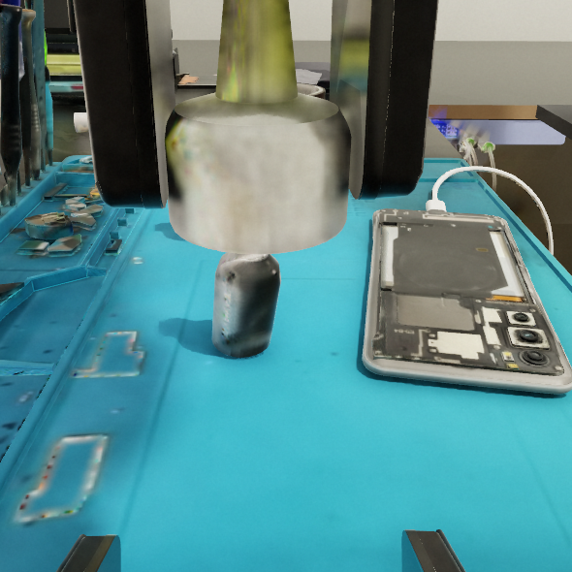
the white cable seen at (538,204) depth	43.4 cm.
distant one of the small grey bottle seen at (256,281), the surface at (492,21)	The surface at (492,21).
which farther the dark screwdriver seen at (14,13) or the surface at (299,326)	The dark screwdriver seen at (14,13).
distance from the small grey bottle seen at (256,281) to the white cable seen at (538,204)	29.2 cm.
